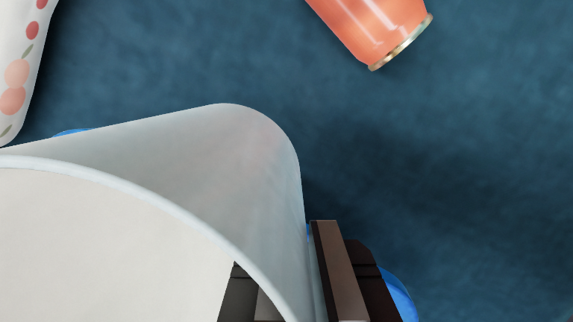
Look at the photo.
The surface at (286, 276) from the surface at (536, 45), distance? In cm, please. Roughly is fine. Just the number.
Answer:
29
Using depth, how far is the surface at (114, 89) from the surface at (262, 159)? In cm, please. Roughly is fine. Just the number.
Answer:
26
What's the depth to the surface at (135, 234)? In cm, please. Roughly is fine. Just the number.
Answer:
13
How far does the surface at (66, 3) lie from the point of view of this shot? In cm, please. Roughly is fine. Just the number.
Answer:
27
